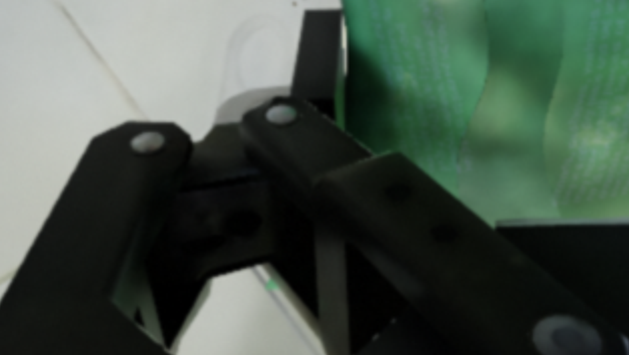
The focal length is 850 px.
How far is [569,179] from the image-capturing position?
15.0 centimetres

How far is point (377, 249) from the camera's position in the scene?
94 millimetres

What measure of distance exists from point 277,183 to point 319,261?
1.2cm

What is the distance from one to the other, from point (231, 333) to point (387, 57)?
0.804ft

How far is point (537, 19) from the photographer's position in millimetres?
136

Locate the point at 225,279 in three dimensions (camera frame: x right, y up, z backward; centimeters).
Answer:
(-3.7, -4.2, -35.8)

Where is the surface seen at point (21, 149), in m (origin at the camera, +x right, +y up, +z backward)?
(-0.110, 0.011, -0.329)

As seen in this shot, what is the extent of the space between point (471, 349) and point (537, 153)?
0.071 metres

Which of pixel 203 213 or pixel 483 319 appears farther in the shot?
pixel 203 213

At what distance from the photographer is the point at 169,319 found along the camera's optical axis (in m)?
0.122

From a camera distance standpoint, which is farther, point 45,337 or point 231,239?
point 231,239

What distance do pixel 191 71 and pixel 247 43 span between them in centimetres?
2.3

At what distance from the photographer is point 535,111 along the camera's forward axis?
14.2cm

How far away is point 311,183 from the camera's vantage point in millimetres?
107

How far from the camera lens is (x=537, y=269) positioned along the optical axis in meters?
0.086

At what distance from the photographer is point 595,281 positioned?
0.307 feet

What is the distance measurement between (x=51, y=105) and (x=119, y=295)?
24.1 centimetres

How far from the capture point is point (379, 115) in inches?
5.89

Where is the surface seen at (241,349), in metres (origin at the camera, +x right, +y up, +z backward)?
(-0.031, -0.074, -0.374)

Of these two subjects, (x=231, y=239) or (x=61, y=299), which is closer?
(x=61, y=299)

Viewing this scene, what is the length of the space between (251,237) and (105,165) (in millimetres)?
23
